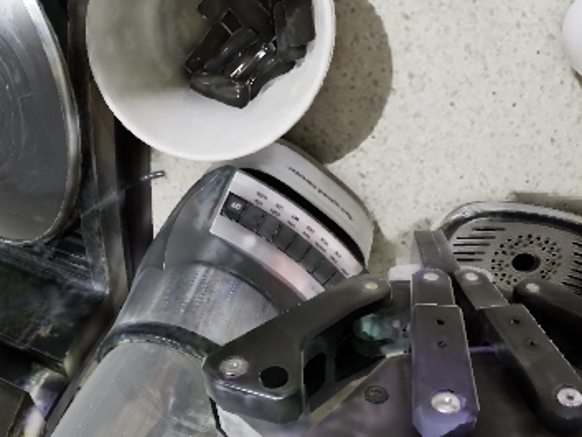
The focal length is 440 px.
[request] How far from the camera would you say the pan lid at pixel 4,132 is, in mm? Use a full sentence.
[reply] The range from the camera to the pan lid at pixel 4,132 is 288 millimeters.
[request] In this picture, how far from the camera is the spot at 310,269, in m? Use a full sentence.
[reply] In camera coordinates, the spot at 310,269 has a depth of 0.301 meters.
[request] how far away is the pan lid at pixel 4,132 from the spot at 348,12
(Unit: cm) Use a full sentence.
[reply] The 3D distance between the spot at 348,12 and the pan lid at pixel 4,132 comes to 27.0 centimeters.
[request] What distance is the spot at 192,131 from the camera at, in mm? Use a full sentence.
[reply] The estimated depth of the spot at 192,131 from the camera is 291 millimeters.
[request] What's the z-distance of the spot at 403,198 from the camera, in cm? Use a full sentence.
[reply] The spot at 403,198 has a depth from the camera of 34.7 centimeters.
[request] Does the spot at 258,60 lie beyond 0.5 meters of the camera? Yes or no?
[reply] No.
